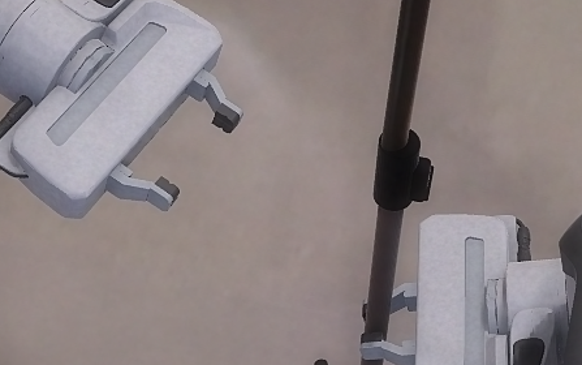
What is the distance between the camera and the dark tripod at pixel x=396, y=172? Approximately 0.98 metres.
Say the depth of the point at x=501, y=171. Approximately 1.85 metres.
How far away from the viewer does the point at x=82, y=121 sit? Approximately 1.07 metres.
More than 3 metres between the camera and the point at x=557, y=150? No.
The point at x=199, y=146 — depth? Approximately 1.86 metres.
